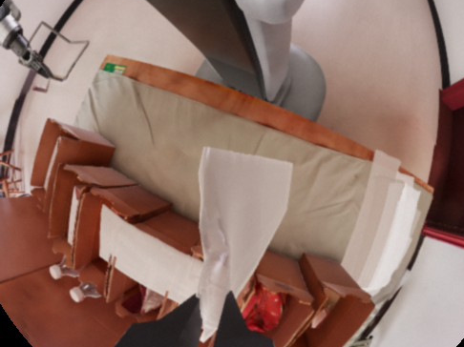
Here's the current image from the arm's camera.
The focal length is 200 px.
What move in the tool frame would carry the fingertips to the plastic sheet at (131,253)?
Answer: Left 17.3 centimeters, down 8.6 centimeters, forward 20.2 centimeters.
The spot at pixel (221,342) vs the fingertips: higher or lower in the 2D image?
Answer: Lower.
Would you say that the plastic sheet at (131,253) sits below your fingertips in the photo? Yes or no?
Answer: No.
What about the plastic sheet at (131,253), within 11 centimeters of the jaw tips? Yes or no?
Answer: No.
